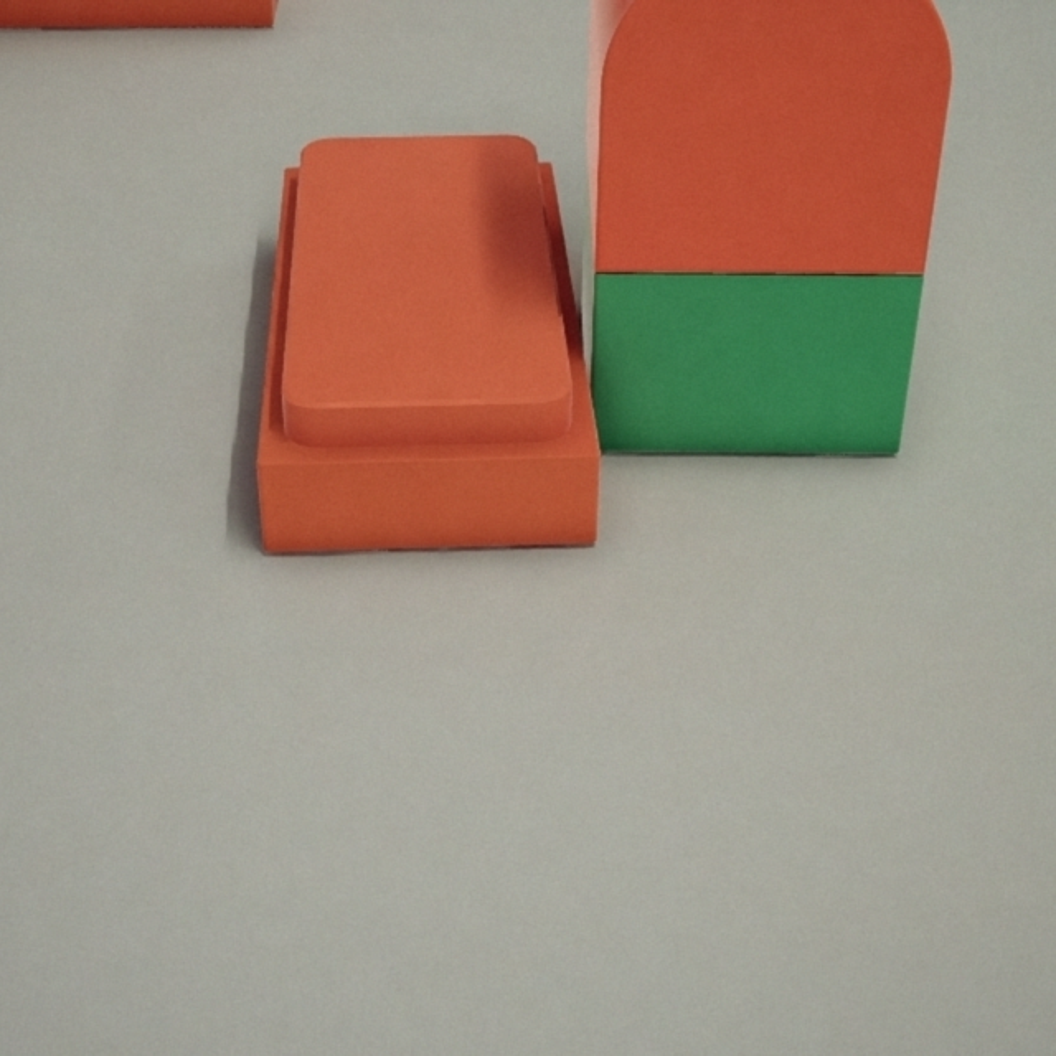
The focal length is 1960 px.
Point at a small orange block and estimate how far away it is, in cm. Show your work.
Position in the image: (390, 421)
Endpoints: (267, 345), (580, 338)
Apparent size = sqrt((580 - 267)^2 + (345 - 338)^2) = 313 px
Physical size ≈ 3.1 cm
Depth = focal length * physical size / apparent size = 1960 * 3.1 / 313 = 19.4 cm
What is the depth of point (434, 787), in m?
0.158
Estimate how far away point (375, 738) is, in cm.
16.3
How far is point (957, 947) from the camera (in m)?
0.144
